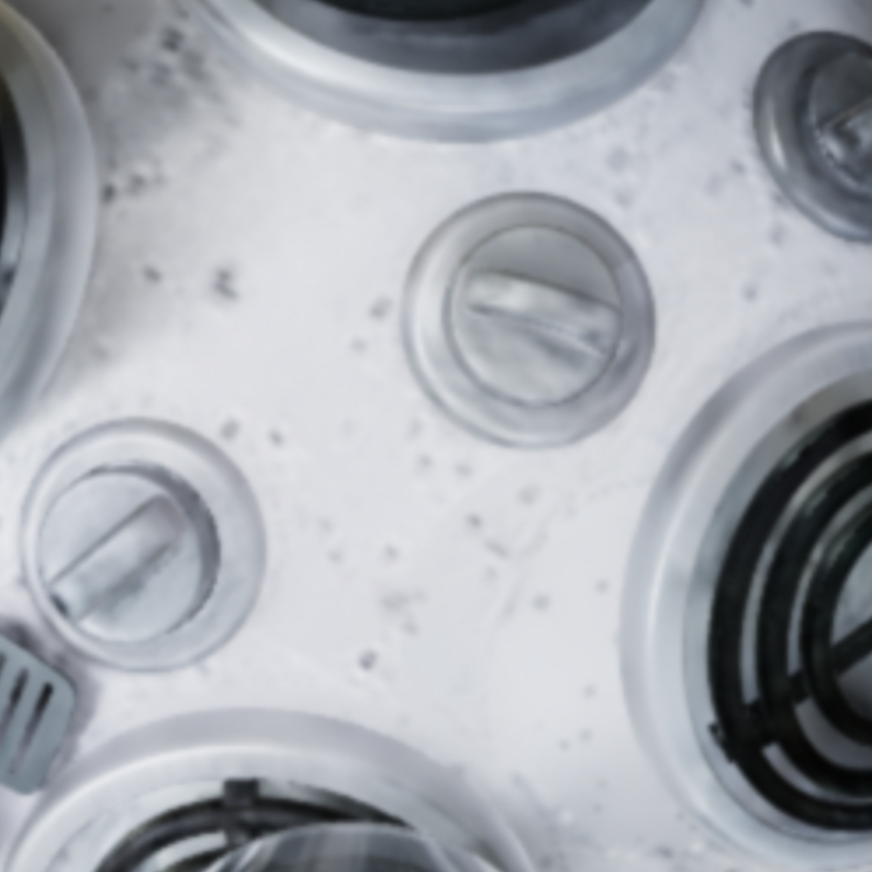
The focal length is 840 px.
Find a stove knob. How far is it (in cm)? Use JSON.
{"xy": [134, 569], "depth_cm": 15.2}
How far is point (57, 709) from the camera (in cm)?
16.6
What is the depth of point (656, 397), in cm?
17.2
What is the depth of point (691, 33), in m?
0.170
